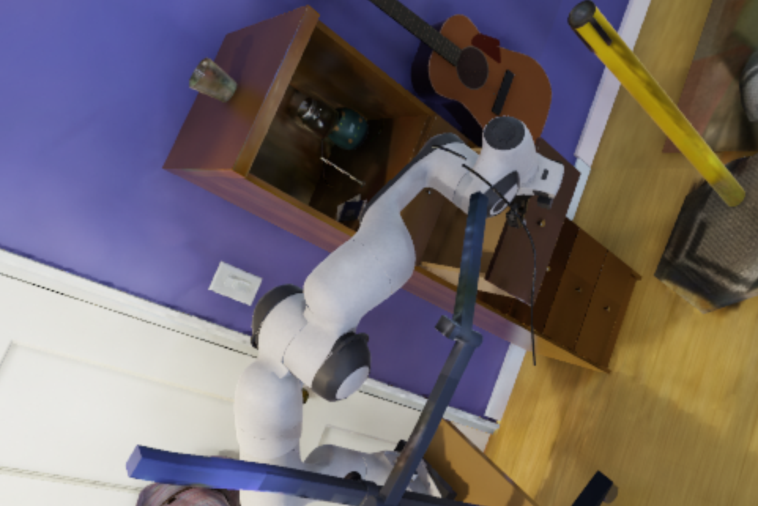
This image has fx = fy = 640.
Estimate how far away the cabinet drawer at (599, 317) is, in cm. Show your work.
Actual size ≈ 35.7 cm
Edges: (586, 359), (620, 258)
Size in pixels = √((620 - 586)² + (359 - 258)²) = 107 px
Depth = focal length · actual size / size in pixels = 640 · 35.7 / 107 = 213.5 cm
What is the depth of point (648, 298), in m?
2.230
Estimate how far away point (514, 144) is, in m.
1.063
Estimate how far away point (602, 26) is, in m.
1.464
